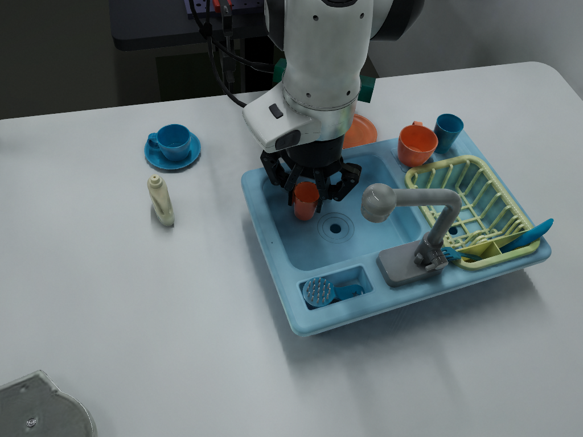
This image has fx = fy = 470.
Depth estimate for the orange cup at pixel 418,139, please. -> 73.4 cm
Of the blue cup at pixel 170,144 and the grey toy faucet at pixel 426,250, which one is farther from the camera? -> the blue cup
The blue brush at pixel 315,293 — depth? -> 59.3 cm
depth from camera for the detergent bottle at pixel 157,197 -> 70.4 cm
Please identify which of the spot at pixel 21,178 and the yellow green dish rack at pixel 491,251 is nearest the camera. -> the yellow green dish rack at pixel 491,251
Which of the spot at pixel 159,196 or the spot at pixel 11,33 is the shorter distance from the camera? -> the spot at pixel 159,196
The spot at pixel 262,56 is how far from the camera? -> 110.4 cm
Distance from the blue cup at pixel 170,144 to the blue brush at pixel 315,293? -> 42.2 cm
